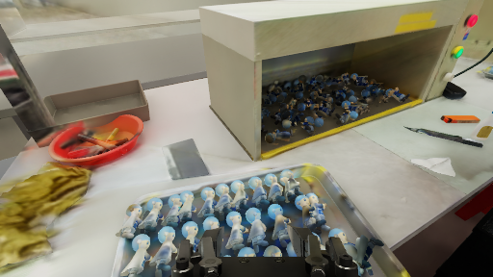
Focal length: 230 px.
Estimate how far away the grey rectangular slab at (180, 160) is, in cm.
48.7
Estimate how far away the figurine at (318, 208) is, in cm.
35.1
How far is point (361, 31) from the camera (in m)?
0.457
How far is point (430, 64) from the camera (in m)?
0.654
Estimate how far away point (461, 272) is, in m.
0.746
